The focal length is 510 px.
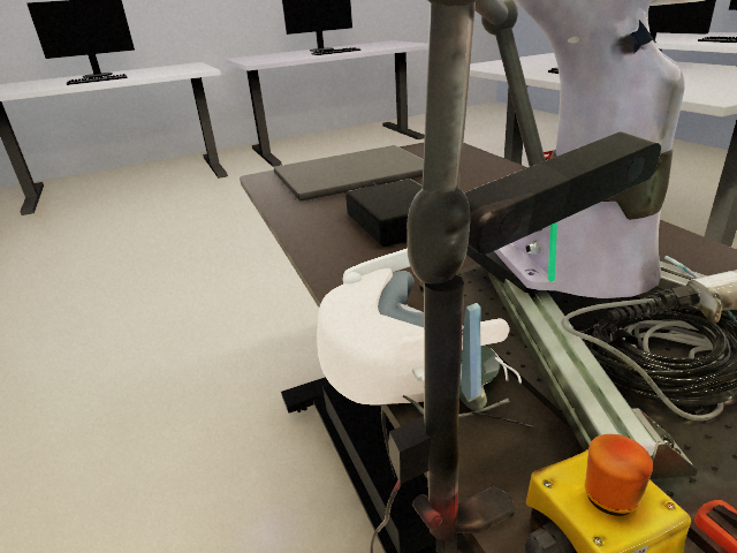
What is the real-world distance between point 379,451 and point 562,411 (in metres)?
0.766

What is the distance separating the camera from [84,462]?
1415 millimetres

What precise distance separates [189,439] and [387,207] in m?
1.006

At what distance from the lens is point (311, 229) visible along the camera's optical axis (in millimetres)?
927

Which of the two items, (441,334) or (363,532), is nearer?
(441,334)

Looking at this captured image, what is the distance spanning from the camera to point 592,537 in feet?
1.057

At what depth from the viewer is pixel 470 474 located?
441mm

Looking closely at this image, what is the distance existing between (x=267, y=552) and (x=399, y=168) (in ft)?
3.008

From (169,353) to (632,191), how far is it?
1.700 meters

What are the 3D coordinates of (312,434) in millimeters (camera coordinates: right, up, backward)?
(-159, -452, -1449)

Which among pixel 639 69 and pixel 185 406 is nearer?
pixel 639 69

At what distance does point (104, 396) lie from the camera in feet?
5.425

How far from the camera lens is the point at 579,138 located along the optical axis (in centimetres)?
50.8

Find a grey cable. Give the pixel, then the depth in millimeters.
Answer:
[586, 309], 522 millimeters

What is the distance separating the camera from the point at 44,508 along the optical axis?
4.232ft

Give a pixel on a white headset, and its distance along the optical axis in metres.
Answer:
(386, 368), 0.478 metres

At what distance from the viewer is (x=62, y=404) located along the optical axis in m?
1.632

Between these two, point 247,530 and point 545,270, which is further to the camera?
point 247,530

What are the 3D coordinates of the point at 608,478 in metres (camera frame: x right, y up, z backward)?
(0.149, -0.126, -0.316)
